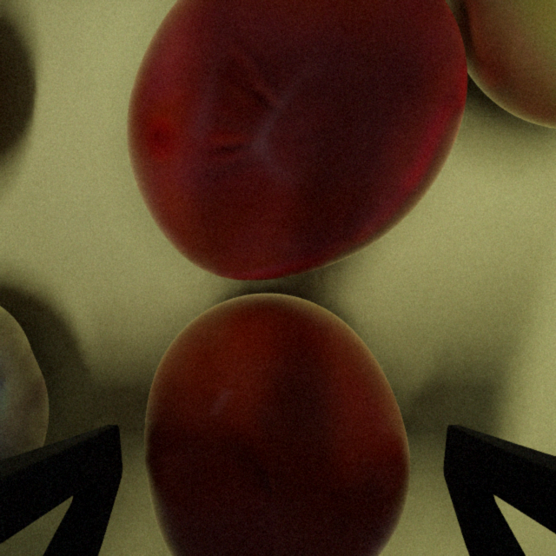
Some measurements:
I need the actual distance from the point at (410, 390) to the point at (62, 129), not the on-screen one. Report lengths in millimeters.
Approximately 133 millimeters
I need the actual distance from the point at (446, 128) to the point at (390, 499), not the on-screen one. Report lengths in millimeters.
Approximately 75 millimeters
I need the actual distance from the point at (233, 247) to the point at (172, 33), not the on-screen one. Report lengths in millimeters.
Approximately 39 millimeters
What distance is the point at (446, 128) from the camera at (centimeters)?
Approximately 9 centimeters
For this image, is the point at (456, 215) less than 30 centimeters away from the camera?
Yep
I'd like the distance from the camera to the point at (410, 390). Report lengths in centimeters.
Approximately 15 centimeters
